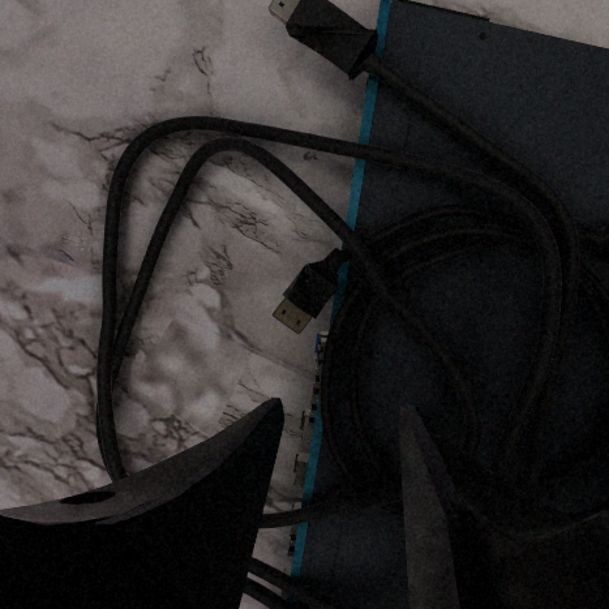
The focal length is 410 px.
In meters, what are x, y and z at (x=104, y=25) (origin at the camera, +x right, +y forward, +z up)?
(-0.093, 0.222, 0.137)

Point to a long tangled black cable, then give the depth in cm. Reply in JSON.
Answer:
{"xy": [316, 33], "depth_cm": 16.2}

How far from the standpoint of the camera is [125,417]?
0.824 feet

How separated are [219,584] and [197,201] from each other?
0.589 feet

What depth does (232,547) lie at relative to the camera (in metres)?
0.101

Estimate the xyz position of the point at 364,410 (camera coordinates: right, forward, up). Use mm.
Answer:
(30, 189, -48)

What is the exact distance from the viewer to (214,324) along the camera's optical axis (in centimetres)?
23.7

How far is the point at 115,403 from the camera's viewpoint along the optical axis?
0.251m

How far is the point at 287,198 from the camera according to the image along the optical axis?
22.2 cm

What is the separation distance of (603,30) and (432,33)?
111 mm

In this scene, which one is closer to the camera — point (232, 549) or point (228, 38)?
point (232, 549)

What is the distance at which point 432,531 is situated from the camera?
73 millimetres

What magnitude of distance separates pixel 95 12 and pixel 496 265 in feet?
0.748

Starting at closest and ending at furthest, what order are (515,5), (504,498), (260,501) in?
(504,498) < (260,501) < (515,5)

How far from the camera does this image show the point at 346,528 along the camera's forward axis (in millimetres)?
198

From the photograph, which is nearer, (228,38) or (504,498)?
(504,498)

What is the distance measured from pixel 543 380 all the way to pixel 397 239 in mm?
82

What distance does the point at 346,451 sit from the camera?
0.632 ft
